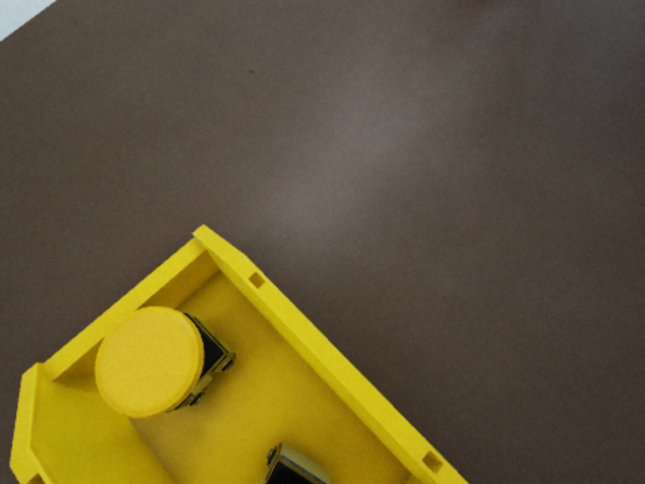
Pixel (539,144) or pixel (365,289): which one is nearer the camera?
pixel (365,289)
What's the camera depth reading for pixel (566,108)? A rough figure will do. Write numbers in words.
twenty-nine centimetres
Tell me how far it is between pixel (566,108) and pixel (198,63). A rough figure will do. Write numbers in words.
thirty centimetres
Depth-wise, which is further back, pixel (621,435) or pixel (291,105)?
pixel (291,105)
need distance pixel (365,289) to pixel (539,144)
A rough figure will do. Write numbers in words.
eighteen centimetres
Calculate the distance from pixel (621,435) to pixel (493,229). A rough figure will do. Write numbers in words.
thirteen centimetres
